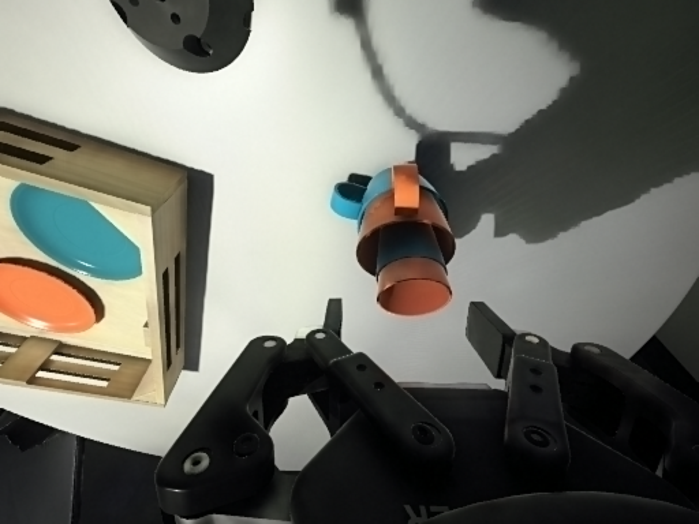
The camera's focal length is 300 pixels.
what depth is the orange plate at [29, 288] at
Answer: 28.8 cm.
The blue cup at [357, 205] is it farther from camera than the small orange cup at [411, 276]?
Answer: Yep.
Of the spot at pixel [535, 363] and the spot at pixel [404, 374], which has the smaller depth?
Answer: The spot at pixel [535, 363].
